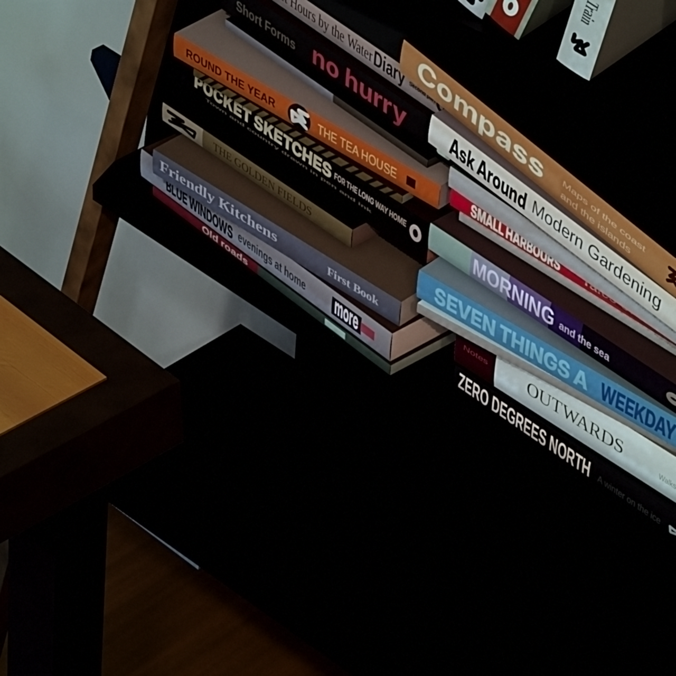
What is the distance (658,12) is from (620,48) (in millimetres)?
34

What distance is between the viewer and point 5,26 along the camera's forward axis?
2.11 metres

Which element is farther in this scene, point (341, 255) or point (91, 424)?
point (341, 255)

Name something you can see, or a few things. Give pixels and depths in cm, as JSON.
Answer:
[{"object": "book", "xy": [227, 66], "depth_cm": 166.2}]

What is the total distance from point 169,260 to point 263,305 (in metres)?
0.43

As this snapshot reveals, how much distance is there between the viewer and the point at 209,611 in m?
2.19

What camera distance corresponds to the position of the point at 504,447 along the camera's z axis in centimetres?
156.8

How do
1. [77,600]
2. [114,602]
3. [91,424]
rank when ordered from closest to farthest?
[91,424] < [77,600] < [114,602]

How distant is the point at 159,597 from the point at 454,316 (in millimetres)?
702

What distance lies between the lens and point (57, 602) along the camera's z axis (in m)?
1.55

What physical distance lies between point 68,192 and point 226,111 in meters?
0.48

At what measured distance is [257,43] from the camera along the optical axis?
1.67m

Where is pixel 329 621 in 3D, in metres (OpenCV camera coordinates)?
(-0.006, 0.192, 1.815)

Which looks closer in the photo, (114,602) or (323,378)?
(323,378)

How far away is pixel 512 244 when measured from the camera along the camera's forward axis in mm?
1554

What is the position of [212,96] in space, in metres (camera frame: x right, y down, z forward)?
(-0.079, -0.152, 1.694)

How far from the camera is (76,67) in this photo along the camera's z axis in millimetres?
2065

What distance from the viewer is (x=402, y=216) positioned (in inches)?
62.85
